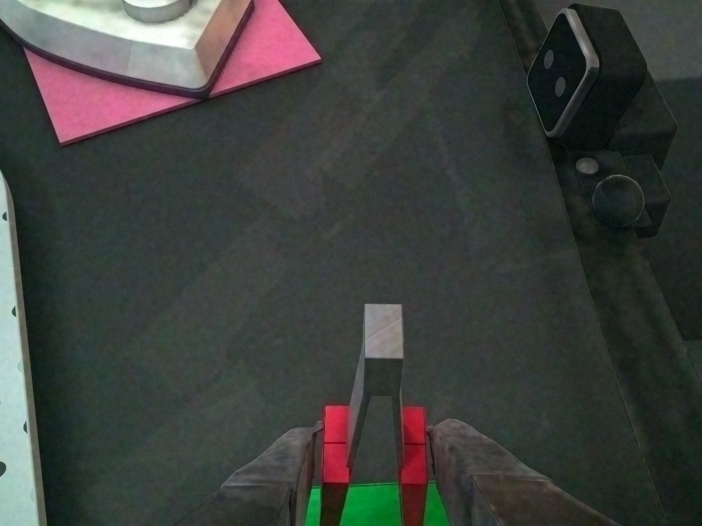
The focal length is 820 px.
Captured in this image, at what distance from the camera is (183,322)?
1.016ft

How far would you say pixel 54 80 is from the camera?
39.5 centimetres

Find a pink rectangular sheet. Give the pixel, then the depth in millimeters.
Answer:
(71, 90), 391 millimeters

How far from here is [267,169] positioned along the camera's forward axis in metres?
0.359

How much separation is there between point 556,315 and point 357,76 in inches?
6.29

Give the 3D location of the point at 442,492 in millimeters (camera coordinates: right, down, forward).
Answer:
(17, 43, 153)

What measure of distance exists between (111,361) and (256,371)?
0.177 feet

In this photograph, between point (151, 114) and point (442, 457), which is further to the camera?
point (151, 114)

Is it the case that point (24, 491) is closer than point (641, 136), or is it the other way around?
point (24, 491)

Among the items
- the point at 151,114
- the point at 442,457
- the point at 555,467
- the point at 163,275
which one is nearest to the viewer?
the point at 442,457

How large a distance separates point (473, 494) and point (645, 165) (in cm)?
26.6

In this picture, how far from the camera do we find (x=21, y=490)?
241 mm

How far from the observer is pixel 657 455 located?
0.897 ft

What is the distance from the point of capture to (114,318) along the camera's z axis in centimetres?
31.2

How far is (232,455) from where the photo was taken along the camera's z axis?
0.905 feet

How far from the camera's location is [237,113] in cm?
38.2

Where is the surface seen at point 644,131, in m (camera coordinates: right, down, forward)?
(0.127, -0.057, 0.354)

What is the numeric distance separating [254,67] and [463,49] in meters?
0.104
